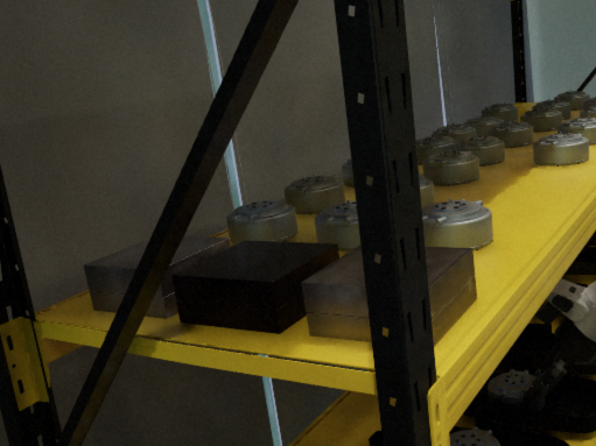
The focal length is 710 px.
> From the camera, how far is the surface at <107, 270> (cm)? Return JSON.
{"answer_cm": 74.4}
> The plain black box at <253, 295> or the grey metal cylinder at <460, 164>, which one's closer? Return JSON.
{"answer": "plain black box"}
> i need the depth for the surface at <380, 345>
(in cm) Return JSON.
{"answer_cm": 47.0}
> Camera distance of the surface at <492, 254> (cm)? Return JSON.
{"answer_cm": 77.8}
> I want to know how far the surface at <401, 354> is from the surface at <344, 25>. (in cm) Return JSON.
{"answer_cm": 21.3}
> Which one is more distant from the lens: the surface at <401, 354> or the surface at <542, 207>? Return JSON.
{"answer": "surface at <542, 207>"}
